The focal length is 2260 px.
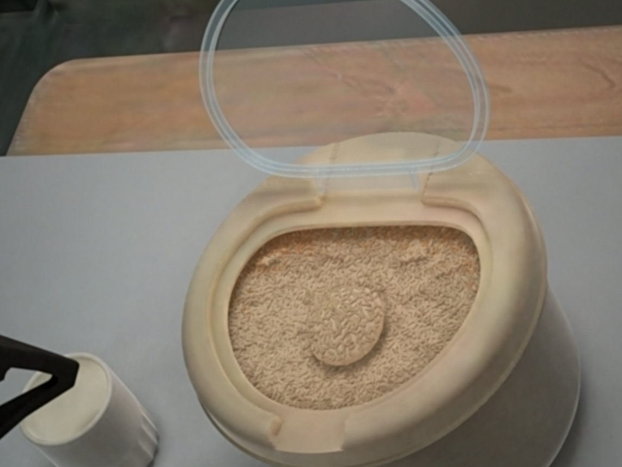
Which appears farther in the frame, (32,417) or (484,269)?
(32,417)

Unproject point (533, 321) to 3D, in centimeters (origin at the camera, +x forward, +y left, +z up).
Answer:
(115.8, -11.4, -4.5)

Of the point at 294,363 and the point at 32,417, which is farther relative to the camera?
the point at 32,417

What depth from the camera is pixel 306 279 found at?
1230 mm

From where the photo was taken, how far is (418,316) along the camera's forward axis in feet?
3.885

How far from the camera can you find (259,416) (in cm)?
116.7

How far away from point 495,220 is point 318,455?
0.153 metres

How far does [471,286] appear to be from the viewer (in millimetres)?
1183

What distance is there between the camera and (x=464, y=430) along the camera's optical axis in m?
1.167

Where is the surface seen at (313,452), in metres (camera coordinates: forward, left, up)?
(1.148, -0.001, -0.111)

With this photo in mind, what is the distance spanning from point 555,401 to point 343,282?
5.17 inches

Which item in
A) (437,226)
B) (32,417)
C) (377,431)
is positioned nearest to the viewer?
(377,431)

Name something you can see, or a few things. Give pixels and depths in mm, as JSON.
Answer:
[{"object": "beige round container", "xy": [335, 63], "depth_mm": 1193}]

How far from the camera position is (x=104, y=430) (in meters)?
1.332

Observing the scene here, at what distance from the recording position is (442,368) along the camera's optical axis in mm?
1137

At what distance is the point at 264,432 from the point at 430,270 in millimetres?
126

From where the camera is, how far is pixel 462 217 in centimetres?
119.5

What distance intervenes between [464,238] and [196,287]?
0.150m
